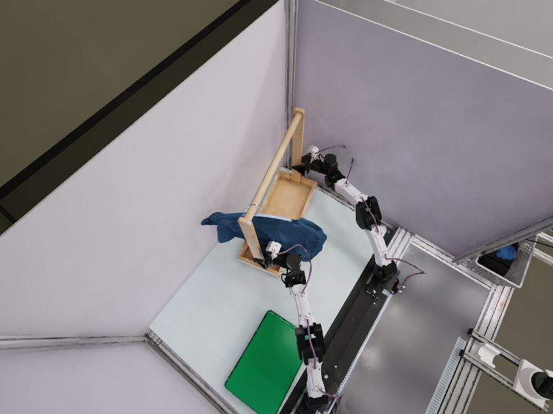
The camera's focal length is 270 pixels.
closest to lens, the green tray seen at (263, 387) or the white perforated basket seen at (489, 277) = green tray
nearest to cam (pixel (479, 63)|pixel (397, 12)) = pixel (479, 63)
which farther pixel (38, 405) vs pixel (351, 142) = pixel (351, 142)
distance from camera to pixel (258, 106) (centimetres) = 106.6
lens-to-pixel (363, 213) distance (centimetres) = 115.3
measured distance the green tray seen at (263, 387) to pixel (351, 142) (centimetres) = 111.3
line length pixel (38, 405) to the white perforated basket seen at (489, 277) (centimetres) = 170.0
pixel (222, 52) camera distance (centimetres) = 75.2
